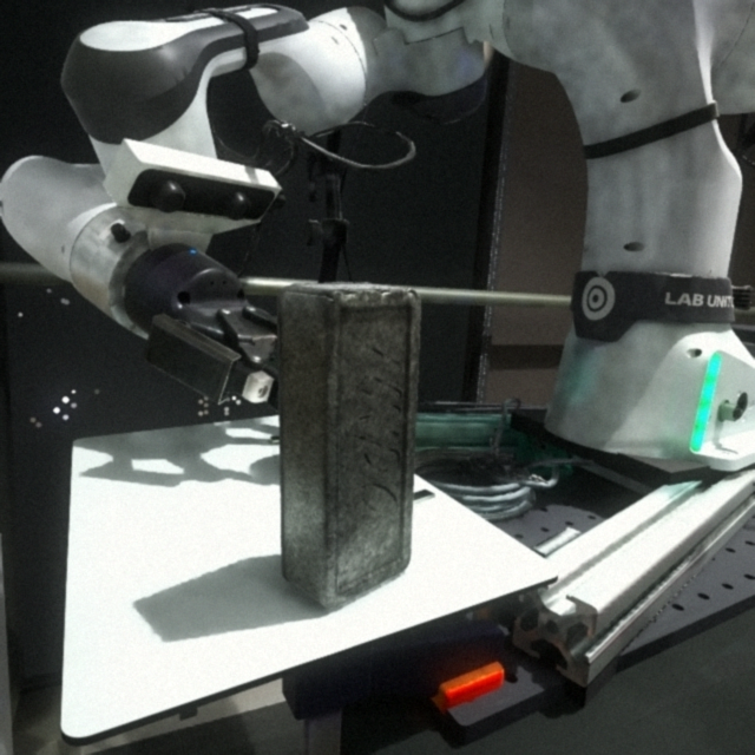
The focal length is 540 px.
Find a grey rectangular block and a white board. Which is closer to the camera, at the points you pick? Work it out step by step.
Grey rectangular block: pixel (341, 354), depth ≈ 19.8 cm
White board: pixel (204, 588), depth ≈ 23.0 cm
Comparison: 19.8 < 23.0
Answer: grey rectangular block
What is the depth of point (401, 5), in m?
0.610
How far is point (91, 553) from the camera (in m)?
0.254
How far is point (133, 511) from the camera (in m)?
0.298
